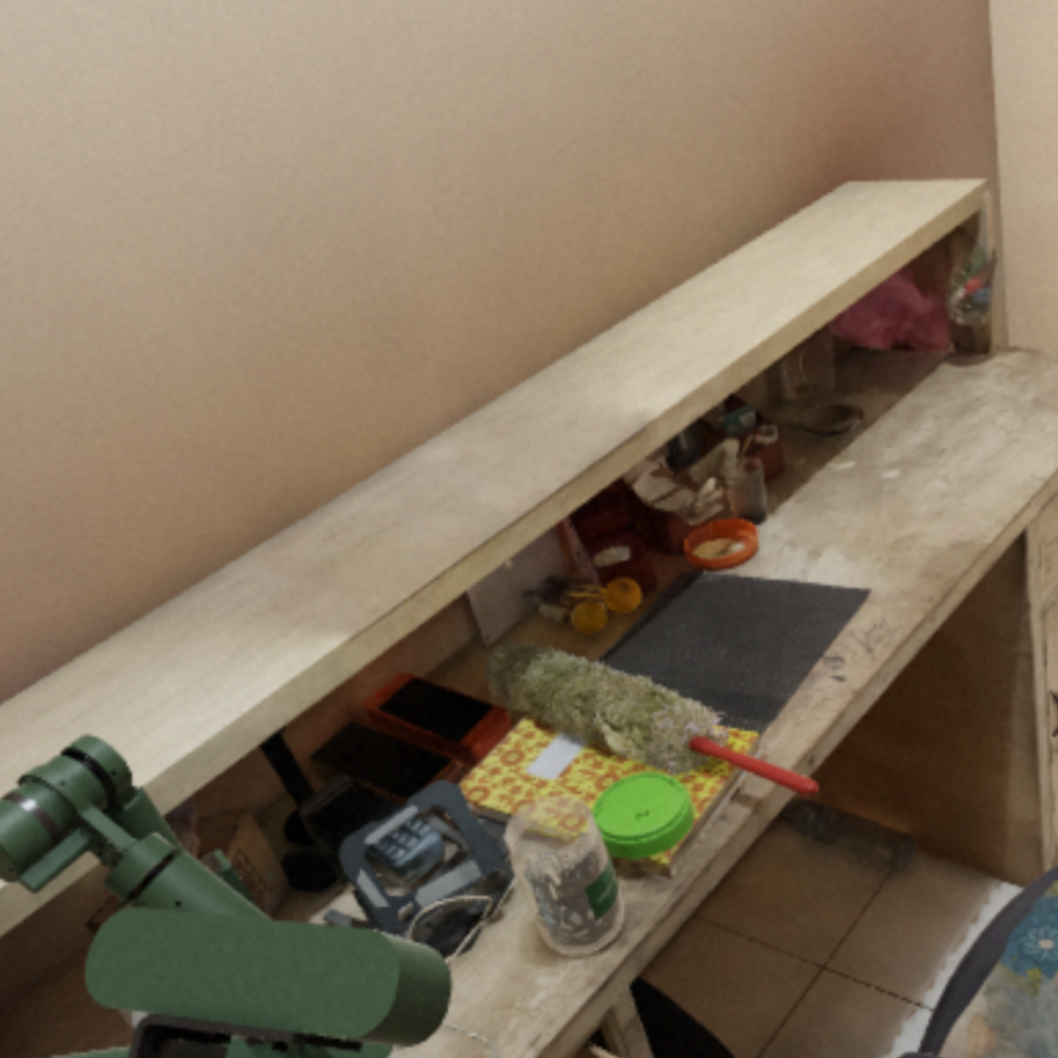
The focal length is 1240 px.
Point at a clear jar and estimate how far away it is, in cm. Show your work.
Pixel: (572, 888)
Opposite edges: (536, 800), (596, 950)
Apparent span = sqrt((596 - 536)**2 + (950 - 800)**2) = 162 px
Physical span ~ 16.6 cm
Distance from the camera = focal length * physical span / apparent span = 1240 * 16.6 / 162 = 127.1 cm
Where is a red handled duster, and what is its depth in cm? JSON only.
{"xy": [644, 713], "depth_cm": 141.9}
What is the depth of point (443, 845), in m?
1.424
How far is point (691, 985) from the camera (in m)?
2.274
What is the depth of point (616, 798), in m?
1.368
